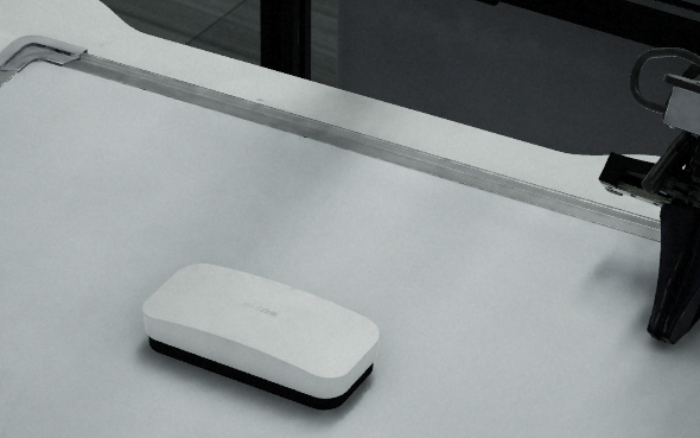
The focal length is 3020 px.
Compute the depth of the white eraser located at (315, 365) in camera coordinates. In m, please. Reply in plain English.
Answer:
Depth: 1.62m.
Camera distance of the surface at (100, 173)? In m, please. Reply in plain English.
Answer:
Maybe 1.82m.
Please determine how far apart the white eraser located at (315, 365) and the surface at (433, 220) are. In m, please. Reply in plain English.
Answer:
It's about 0.19m.
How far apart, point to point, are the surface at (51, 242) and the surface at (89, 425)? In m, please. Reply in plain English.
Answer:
approx 0.17m
